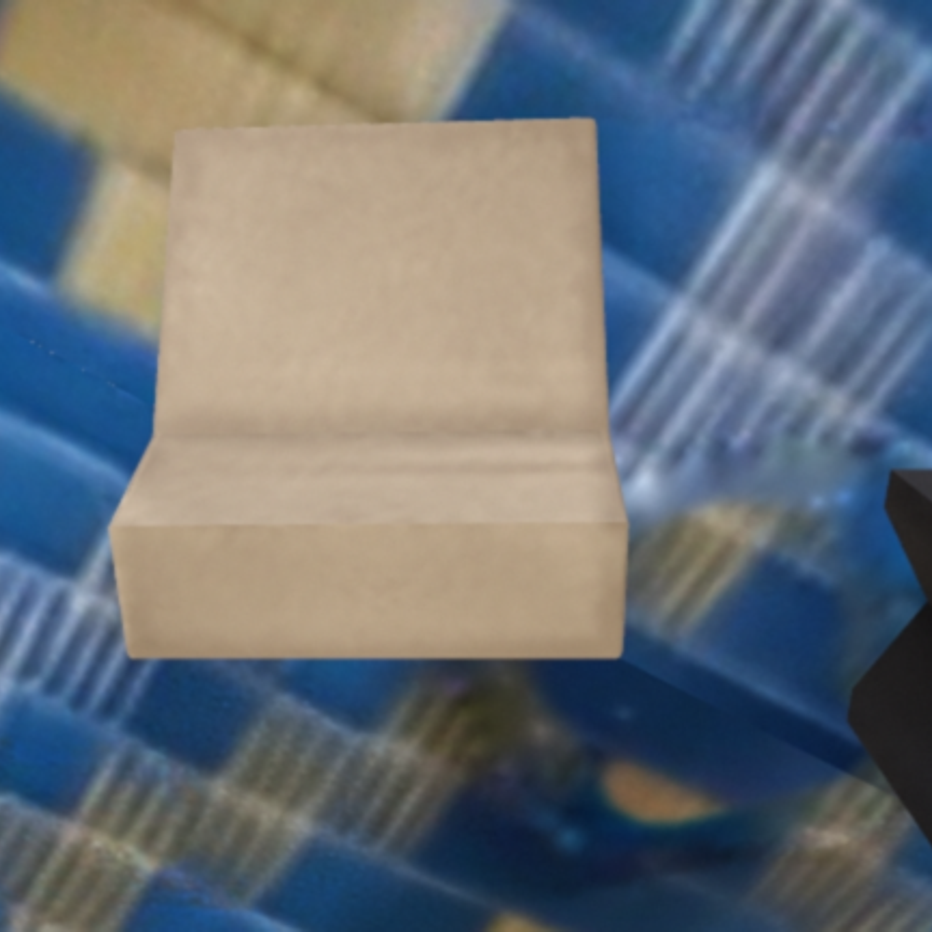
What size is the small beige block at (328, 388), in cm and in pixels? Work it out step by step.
True span ≈ 4.8 cm
Edge pixels: (155, 388), (607, 388)
Span in pixels = 607 − 155 = 452 px
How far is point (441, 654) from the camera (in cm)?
9.3
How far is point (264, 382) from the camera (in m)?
0.104
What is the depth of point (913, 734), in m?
0.069
